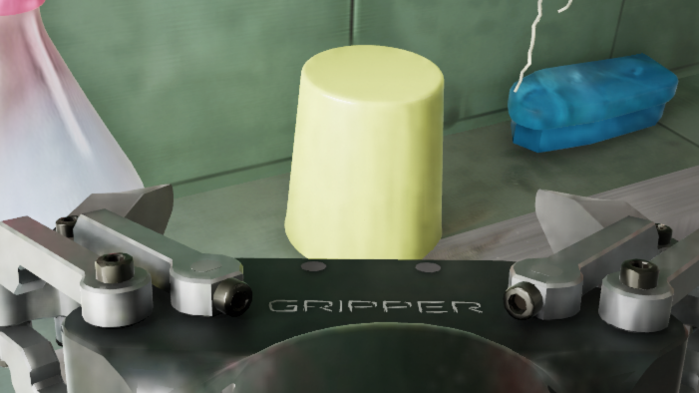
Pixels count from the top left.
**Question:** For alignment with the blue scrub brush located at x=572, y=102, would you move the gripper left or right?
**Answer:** Right

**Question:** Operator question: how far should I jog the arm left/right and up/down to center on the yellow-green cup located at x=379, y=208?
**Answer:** Right 0.6 inches and down 1.9 inches

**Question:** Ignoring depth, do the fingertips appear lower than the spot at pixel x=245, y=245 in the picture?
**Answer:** No

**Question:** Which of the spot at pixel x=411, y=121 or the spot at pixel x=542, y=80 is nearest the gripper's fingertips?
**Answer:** The spot at pixel x=411, y=121

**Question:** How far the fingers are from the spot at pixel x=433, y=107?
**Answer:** 5.0 inches

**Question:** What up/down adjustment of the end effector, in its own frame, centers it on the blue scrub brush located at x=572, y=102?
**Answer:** Down 0.8 inches

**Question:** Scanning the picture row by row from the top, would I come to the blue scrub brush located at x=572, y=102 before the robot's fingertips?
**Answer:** Yes

